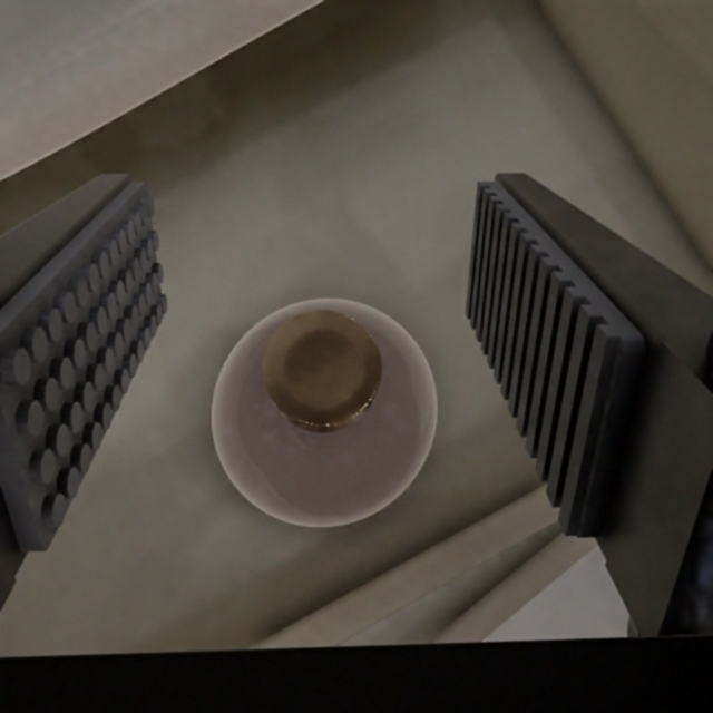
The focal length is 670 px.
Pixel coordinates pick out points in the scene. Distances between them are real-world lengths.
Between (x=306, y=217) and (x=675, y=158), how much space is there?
0.151m

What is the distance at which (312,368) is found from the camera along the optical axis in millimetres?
163

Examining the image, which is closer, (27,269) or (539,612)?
(27,269)

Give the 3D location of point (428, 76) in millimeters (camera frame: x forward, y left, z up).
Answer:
(297, -32, 124)

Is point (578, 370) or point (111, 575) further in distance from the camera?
point (111, 575)

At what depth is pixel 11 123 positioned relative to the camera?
14.1 cm

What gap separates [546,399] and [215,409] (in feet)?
0.528

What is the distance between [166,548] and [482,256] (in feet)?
0.642

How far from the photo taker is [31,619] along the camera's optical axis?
24.3 centimetres

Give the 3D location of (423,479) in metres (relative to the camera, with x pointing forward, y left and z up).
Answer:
(0.259, -0.026, -0.047)

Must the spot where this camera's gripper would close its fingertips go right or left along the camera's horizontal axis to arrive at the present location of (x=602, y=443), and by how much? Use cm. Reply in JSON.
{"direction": "right", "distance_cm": 2.8}

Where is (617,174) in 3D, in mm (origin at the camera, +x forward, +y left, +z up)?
(290, -113, 79)

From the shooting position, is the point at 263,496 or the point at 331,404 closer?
the point at 331,404

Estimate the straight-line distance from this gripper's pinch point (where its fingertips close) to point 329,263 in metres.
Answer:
0.172

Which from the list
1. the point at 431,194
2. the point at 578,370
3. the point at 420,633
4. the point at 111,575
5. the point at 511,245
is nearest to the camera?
the point at 578,370

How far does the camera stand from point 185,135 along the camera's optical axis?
0.942 feet

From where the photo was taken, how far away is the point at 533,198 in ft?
0.290

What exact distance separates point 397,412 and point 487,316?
0.107 metres

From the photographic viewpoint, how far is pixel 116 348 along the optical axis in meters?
0.081

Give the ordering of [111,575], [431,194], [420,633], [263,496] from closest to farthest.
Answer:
[420,633] < [263,496] < [111,575] < [431,194]

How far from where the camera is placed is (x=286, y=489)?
20.3 cm

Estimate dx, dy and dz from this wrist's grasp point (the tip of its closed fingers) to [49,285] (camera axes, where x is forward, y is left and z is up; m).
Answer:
(-0.042, 0.023, -0.010)

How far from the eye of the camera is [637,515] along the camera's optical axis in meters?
0.056

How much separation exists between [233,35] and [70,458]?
0.123 metres

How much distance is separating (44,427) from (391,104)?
26.3cm

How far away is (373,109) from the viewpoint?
293mm

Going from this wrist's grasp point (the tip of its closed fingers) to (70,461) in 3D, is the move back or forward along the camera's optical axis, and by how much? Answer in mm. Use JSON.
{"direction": "back", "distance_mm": 37}
